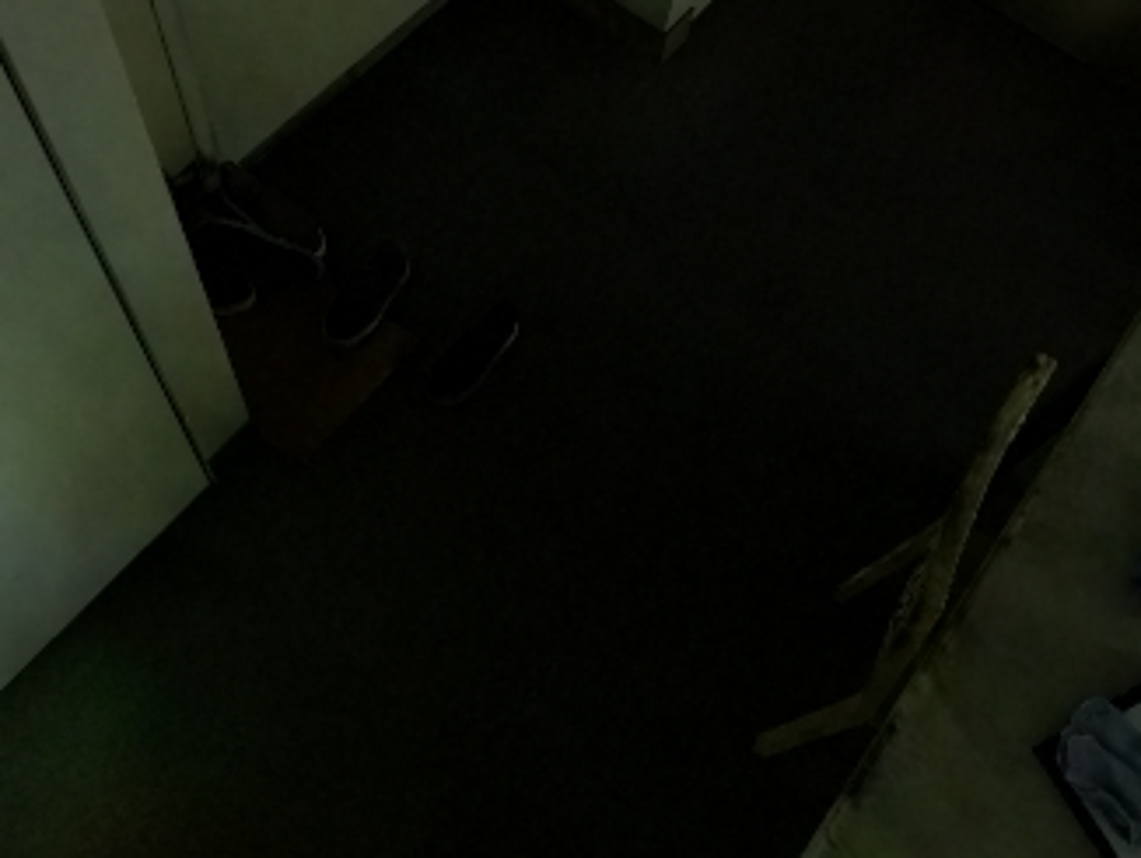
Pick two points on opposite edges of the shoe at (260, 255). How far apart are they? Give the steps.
Physical size ~ 28.6 cm
Opposite edges: (196, 229), (317, 279)
Size in pixels = sqrt((317 - 196)**2 + (279 - 229)**2) = 131 px
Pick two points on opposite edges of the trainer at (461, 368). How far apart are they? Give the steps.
Physical size ~ 27.9 cm
Opposite edges: (430, 400), (517, 313)
Size in pixels = sqrt((517 - 430)**2 + (400 - 313)**2) = 123 px
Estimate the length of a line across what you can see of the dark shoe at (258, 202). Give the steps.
Physical size ~ 27.5 cm
Opposite edges: (221, 179), (325, 245)
Size in pixels = sqrt((325 - 221)**2 + (245 - 179)**2) = 123 px
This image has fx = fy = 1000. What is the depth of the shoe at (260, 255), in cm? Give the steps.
Distance = focal length * physical size / size in pixels = 1000 * 28.6 / 131 = 218.3 cm
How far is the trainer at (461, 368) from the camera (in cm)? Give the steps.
Distance = focal length * physical size / size in pixels = 1000 * 27.9 / 123 = 226.8 cm
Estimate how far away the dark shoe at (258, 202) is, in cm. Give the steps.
Distance = focal length * physical size / size in pixels = 1000 * 27.5 / 123 = 223.6 cm
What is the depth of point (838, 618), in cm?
213.5
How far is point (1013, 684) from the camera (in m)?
1.31
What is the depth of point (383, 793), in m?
1.89
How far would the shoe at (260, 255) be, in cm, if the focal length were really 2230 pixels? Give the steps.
Distance = focal length * physical size / size in pixels = 2230 * 28.6 / 131 = 486.9 cm
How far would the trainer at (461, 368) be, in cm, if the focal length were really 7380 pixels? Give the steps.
Distance = focal length * physical size / size in pixels = 7380 * 27.9 / 123 = 1674.0 cm
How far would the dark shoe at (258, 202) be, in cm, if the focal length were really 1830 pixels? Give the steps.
Distance = focal length * physical size / size in pixels = 1830 * 27.5 / 123 = 409.1 cm
